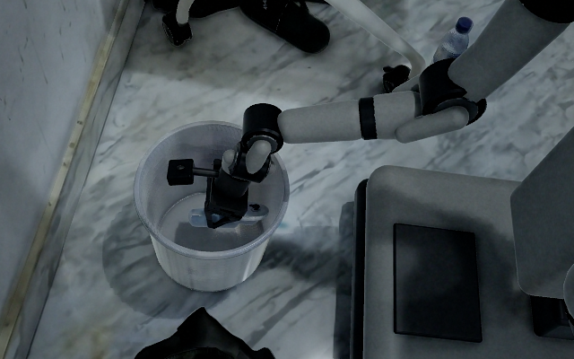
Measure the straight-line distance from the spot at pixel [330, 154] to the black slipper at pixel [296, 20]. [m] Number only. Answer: 0.4
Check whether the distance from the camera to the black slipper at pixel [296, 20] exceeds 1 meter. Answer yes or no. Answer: Yes.
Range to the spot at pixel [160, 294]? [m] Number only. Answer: 1.3
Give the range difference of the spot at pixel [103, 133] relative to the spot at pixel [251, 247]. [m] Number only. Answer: 0.3
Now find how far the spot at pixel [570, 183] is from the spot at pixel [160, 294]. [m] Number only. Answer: 0.8
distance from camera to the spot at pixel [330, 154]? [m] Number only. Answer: 1.4
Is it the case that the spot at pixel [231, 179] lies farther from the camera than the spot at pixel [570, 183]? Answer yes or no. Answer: Yes.
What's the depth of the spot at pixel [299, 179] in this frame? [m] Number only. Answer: 1.4
